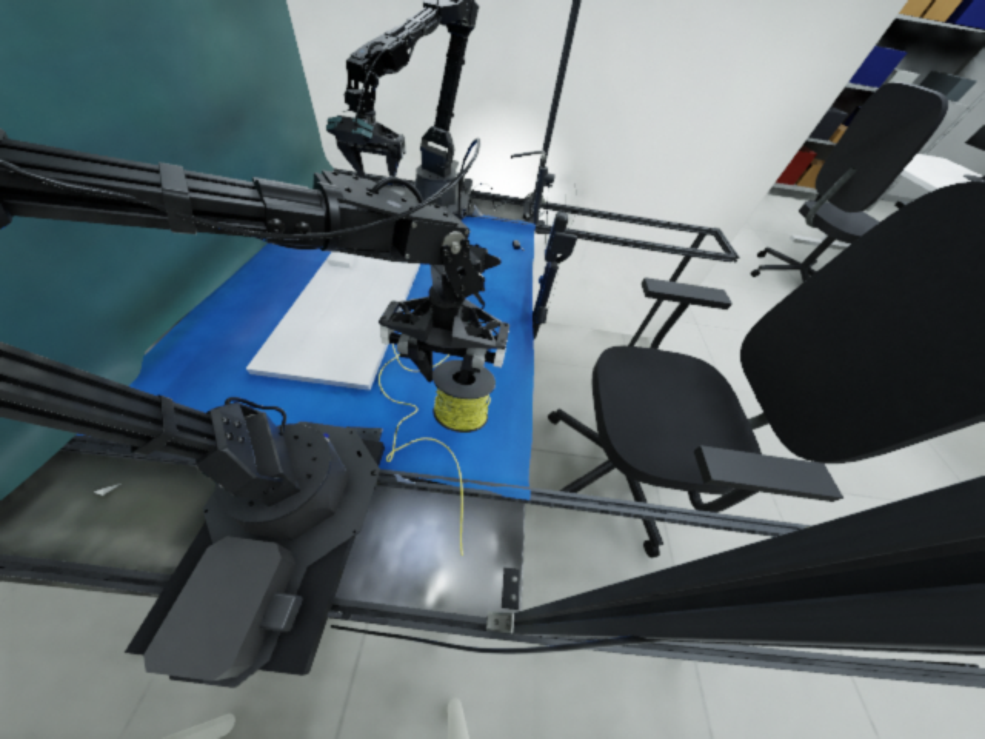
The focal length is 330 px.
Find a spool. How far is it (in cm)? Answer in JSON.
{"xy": [474, 394], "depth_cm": 44.5}
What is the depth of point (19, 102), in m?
0.414
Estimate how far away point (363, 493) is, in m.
0.459
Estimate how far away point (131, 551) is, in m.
0.421
